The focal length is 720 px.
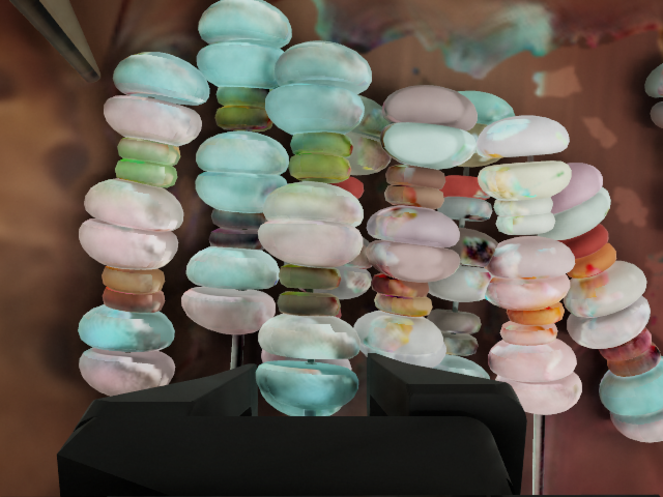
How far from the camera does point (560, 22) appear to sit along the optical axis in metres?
0.240

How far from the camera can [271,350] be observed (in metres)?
0.186

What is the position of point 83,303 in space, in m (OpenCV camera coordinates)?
(-0.075, 0.017, 0.217)

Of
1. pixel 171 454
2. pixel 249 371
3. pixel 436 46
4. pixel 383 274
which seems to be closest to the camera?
pixel 171 454

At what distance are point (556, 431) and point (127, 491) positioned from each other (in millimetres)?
183

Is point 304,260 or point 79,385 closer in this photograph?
point 304,260

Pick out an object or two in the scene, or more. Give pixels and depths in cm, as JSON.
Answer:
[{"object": "candy skewer", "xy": [314, 217], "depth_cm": 18.4}]

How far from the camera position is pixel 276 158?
0.200 metres

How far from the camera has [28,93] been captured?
20.9 cm

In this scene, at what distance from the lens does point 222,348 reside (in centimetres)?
22.7

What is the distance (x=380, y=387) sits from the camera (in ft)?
0.527

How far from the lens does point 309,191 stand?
0.185 metres

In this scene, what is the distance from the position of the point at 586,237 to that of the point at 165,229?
0.130 m

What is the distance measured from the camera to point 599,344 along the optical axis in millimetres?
228

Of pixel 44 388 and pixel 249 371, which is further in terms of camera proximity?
pixel 44 388

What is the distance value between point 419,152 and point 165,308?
93mm

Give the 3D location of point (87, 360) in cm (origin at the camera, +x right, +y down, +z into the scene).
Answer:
(-6.8, 3.1, 19.8)

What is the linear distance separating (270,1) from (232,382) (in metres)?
0.123
